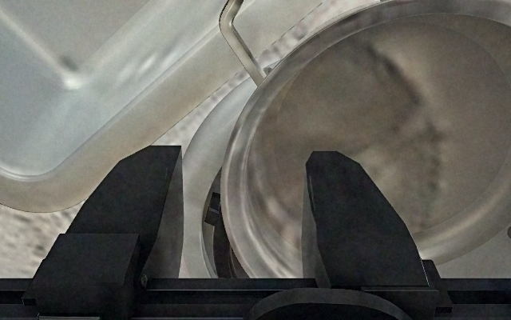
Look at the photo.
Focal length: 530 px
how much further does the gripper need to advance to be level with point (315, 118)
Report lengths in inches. About 1.1in
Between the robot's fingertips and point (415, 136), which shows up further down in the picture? The robot's fingertips
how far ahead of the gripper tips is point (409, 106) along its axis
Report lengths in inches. About 1.1in
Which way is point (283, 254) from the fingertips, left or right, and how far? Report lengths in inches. Right by 0.5in
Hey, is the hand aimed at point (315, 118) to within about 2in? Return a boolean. True
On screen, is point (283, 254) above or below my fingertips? Below
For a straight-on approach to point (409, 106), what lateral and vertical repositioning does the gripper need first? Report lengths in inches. Right by 1.9in / up by 0.4in
